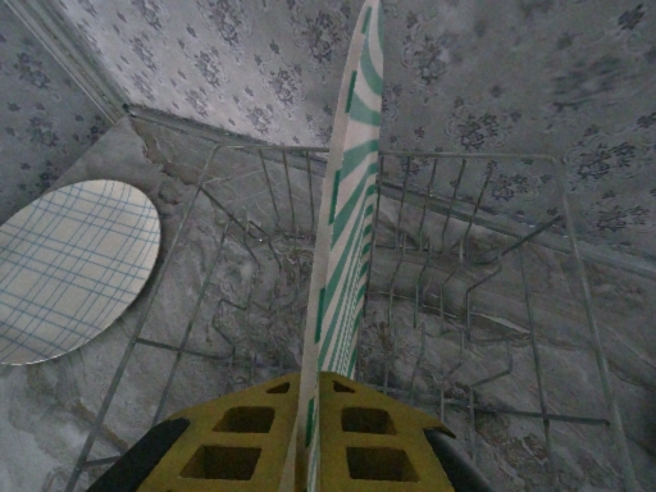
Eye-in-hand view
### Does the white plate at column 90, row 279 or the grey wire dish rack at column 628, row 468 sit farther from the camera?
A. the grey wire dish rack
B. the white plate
B. the white plate

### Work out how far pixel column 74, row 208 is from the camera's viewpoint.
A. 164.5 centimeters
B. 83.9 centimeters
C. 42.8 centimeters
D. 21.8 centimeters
C. 42.8 centimeters

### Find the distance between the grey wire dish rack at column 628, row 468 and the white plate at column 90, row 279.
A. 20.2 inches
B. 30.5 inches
A. 20.2 inches

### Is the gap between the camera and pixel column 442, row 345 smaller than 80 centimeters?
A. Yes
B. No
A. Yes

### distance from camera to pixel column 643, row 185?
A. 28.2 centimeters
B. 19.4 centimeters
A. 28.2 centimeters

